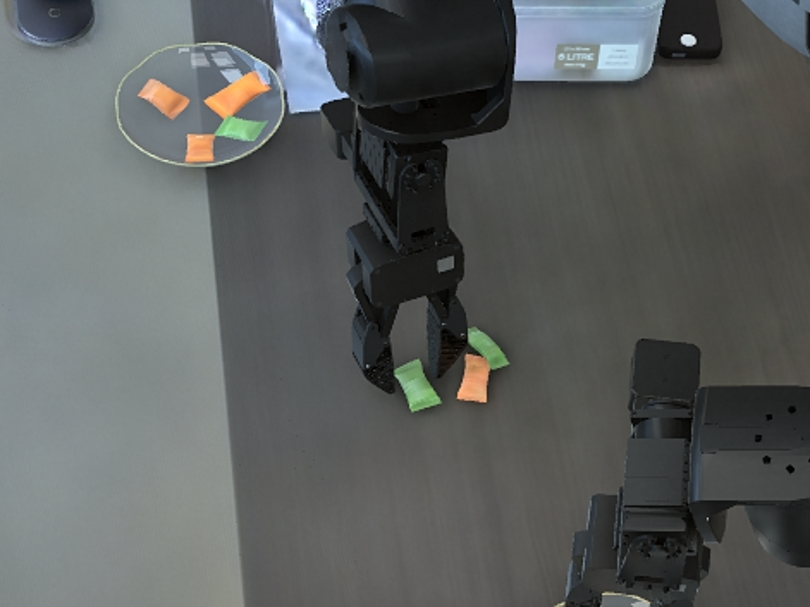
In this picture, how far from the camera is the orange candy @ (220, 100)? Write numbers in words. One hundred eighty-five centimetres
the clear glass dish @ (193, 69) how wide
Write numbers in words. Fifteen centimetres
